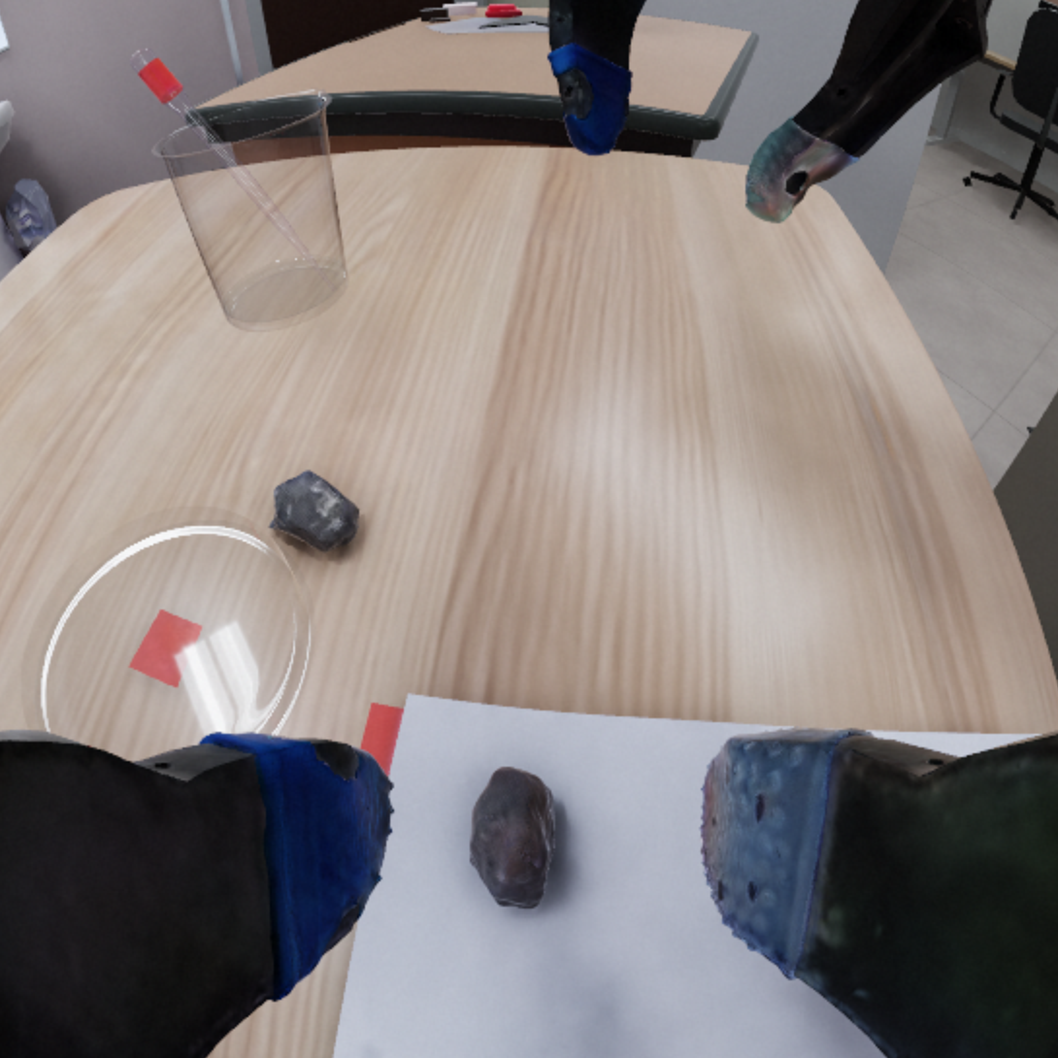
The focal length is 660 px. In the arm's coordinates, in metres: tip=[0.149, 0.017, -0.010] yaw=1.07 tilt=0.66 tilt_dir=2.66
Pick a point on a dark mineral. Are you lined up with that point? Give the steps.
Dark mineral: pixel (515, 818)
Spot straight below the gripper: (539, 841)
Offset right in the image ≈ -0.004 m
Offset up in the image ≈ 0.003 m
Image right, in the arm's axes = (cos(yaw), sin(yaw)) = (cos(1.07), sin(1.07)) = (0.480, 0.877)
Image up, in the arm's axes = (-sin(yaw), cos(yaw)) = (-0.877, 0.480)
Move = offset right × image right + offset up × image up = -0.004 × (0.480, 0.877) + 0.003 × (-0.877, 0.480) = (-0.005, -0.002) m
Target = tip + move = (0.149, 0.017) + (-0.005, -0.002) = (0.144, 0.015) m
Distance to move = √((-0.005)² + (-0.002)²) = 0.005 m
Lined up (within 0.02 m)? 0.005 < 0.02, so yes
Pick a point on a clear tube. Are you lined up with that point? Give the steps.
Clear tube: pixel (169, 94)
Spot straight below the gripper: (539, 841)
Offset right in the image ≈ -0.154 m
Offset up in the image ≈ 0.253 m
Image right, in the arm's axes = (cos(yaw), sin(yaw)) = (cos(1.07), sin(1.07)) = (0.480, 0.877)
Image up, in the arm's axes = (-sin(yaw), cos(yaw)) = (-0.877, 0.480)
Move = offset right × image right + offset up × image up = -0.154 × (0.480, 0.877) + 0.253 × (-0.877, 0.480) = (-0.296, -0.014) m
Target = tip + move = (0.149, 0.017) + (-0.296, -0.014) = (-0.147, 0.003) m
Distance to move = √((-0.296)² + (-0.014)²) = 0.296 m
Lined up (within 0.02 m)? 0.296 ≥ 0.02, so no
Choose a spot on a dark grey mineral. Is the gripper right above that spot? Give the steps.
Dark grey mineral: pixel (301, 513)
Spot straight below the gripper: (539, 841)
Offset right in the image ≈ -0.070 m
Offset up in the image ≈ 0.094 m
Image right, in the arm's axes = (cos(yaw), sin(yaw)) = (cos(1.07), sin(1.07)) = (0.480, 0.877)
Image up, in the arm's axes = (-sin(yaw), cos(yaw)) = (-0.877, 0.480)
Move = offset right × image right + offset up × image up = -0.070 × (0.480, 0.877) + 0.094 × (-0.877, 0.480) = (-0.116, -0.016) m
Target = tip + move = (0.149, 0.017) + (-0.116, -0.016) = (0.033, 0.001) m
Distance to move = √((-0.116)² + (-0.016)²) = 0.117 m
Lined up (within 0.02 m)? 0.117 ≥ 0.02, so no
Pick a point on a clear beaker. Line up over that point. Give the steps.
Clear beaker: pixel (235, 214)
Spot straight below the gripper: (539, 841)
Offset right in the image ≈ -0.116 m
Offset up in the image ≈ 0.210 m
Image right, in the arm's axes = (cos(yaw), sin(yaw)) = (cos(1.07), sin(1.07)) = (0.480, 0.877)
Image up, in the arm's axes = (-sin(yaw), cos(yaw)) = (-0.877, 0.480)
Move = offset right × image right + offset up × image up = -0.116 × (0.480, 0.877) + 0.210 × (-0.877, 0.480) = (-0.240, -0.001) m
Target = tip + move = (0.149, 0.017) + (-0.240, -0.001) = (-0.091, 0.016) m
Distance to move = √((-0.240)² + (-0.001)²) = 0.240 m
Lined up before moving (within 0.02 m)? 0.240 ≥ 0.02, so no
